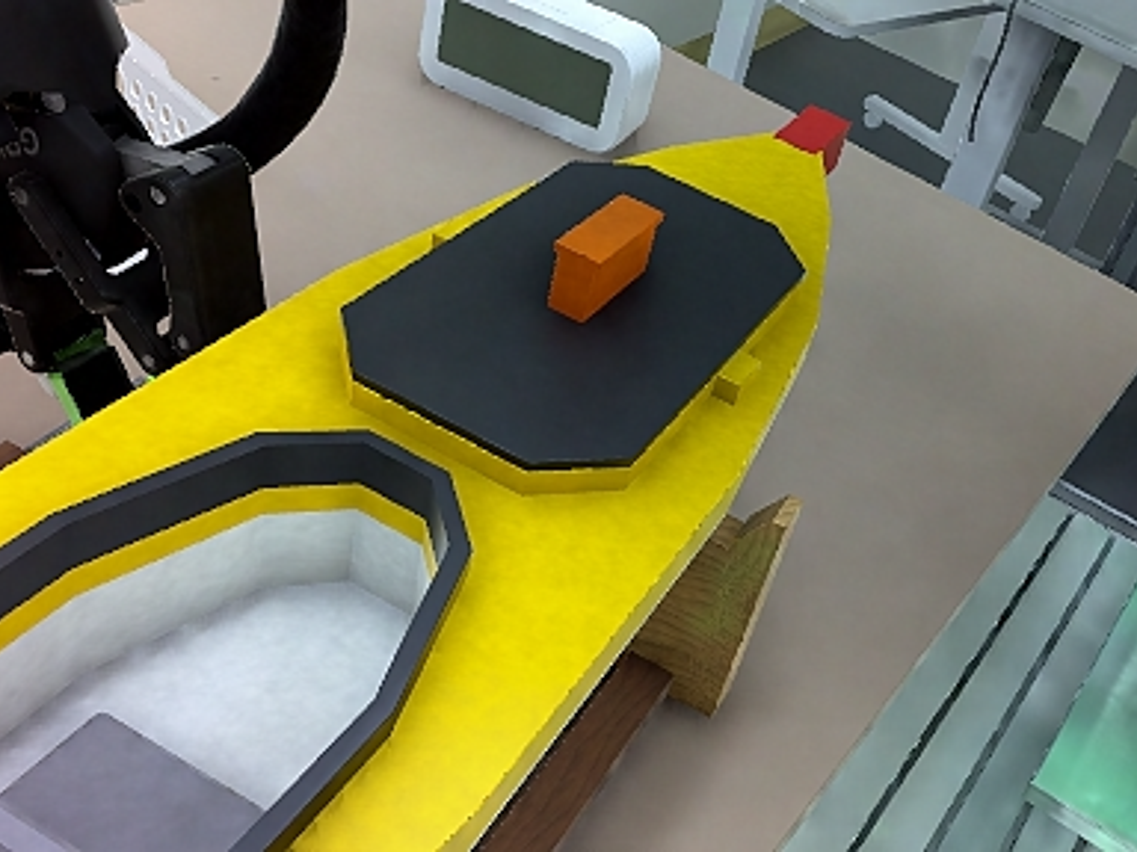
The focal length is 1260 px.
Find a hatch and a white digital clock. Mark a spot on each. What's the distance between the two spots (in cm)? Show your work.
Hatch: pixel (658, 264), depth ≈ 40.1 cm
White digital clock: pixel (605, 96), depth ≈ 73.5 cm
Offset across the image ≈ 15.0 cm
Depth offset = 73.5 − 40.1 = 33.4 cm
Straight-line distance = √(offset across the image² + depth offset²) = √(15.0² + 33.4²) = 36.6 cm
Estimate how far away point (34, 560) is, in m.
0.263
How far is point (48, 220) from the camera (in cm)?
35.6
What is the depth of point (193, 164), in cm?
34.6
